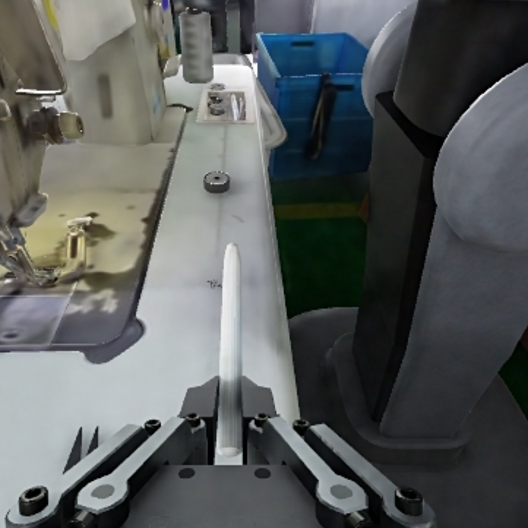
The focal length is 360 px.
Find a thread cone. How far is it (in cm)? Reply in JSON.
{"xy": [201, 37], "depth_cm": 64.4}
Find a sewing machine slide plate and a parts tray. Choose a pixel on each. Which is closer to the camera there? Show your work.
Sewing machine slide plate: at (43, 322), depth ≈ 27.8 cm
Parts tray: at (227, 91), depth ≈ 66.3 cm
Depths: 27.8 < 66.3
Closer: sewing machine slide plate
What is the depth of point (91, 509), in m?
0.073
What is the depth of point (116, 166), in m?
0.458
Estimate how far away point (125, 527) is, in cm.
7.6
